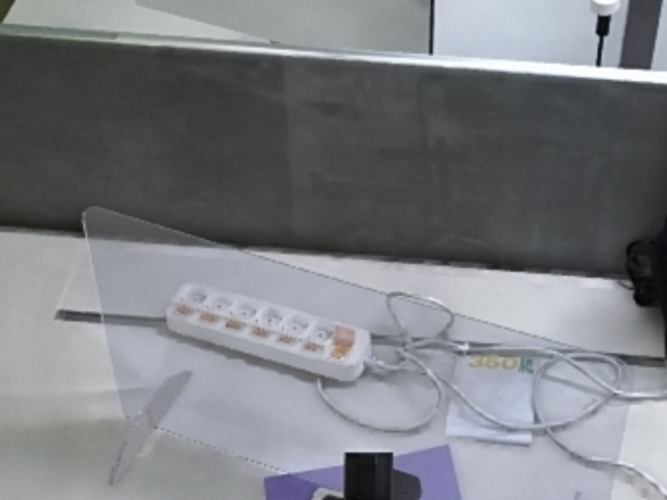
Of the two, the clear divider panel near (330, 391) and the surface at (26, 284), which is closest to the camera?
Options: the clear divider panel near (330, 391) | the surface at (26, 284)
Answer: the clear divider panel near (330, 391)
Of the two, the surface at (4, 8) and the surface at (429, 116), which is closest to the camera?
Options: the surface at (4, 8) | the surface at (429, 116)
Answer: the surface at (429, 116)
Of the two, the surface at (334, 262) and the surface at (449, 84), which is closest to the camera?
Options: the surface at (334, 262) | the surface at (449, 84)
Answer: the surface at (449, 84)
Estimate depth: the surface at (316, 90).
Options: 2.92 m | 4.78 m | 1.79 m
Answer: 1.79 m
